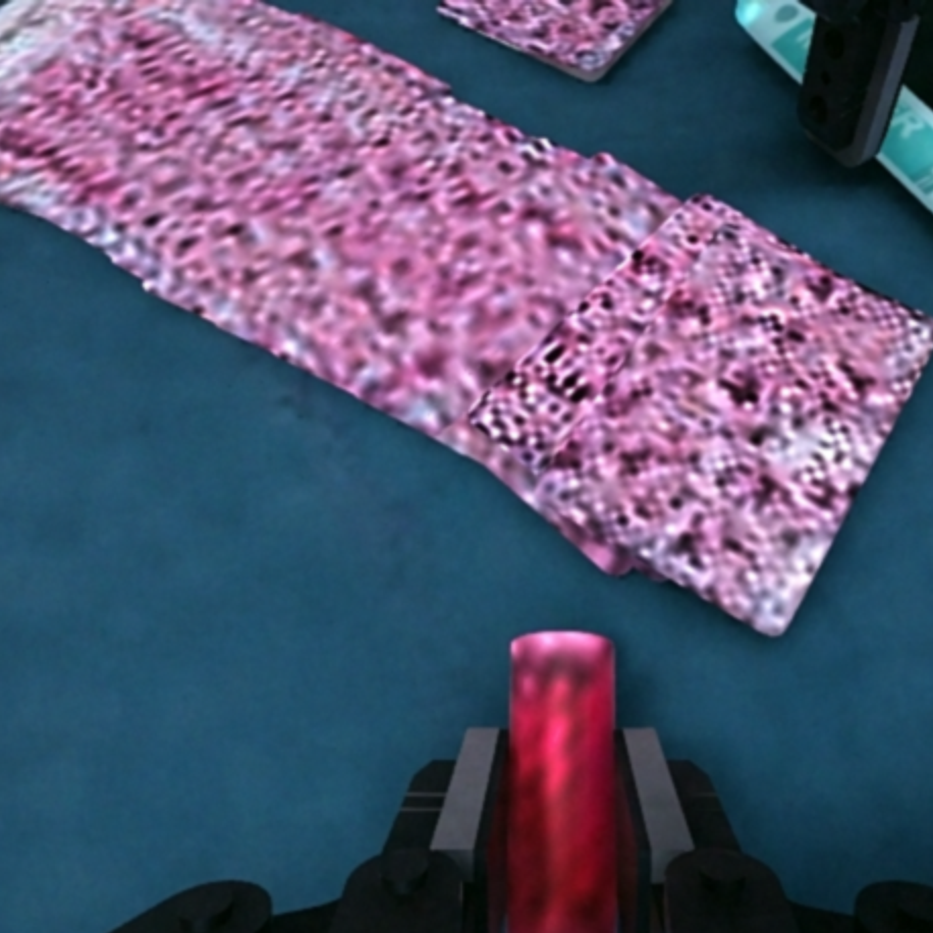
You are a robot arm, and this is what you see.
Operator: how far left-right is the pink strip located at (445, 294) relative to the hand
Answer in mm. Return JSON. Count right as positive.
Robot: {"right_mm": -27}
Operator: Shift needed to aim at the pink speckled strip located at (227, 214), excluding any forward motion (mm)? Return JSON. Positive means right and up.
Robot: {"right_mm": -84, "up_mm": 109}
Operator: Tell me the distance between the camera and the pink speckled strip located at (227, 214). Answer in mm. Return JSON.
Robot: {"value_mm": 196}
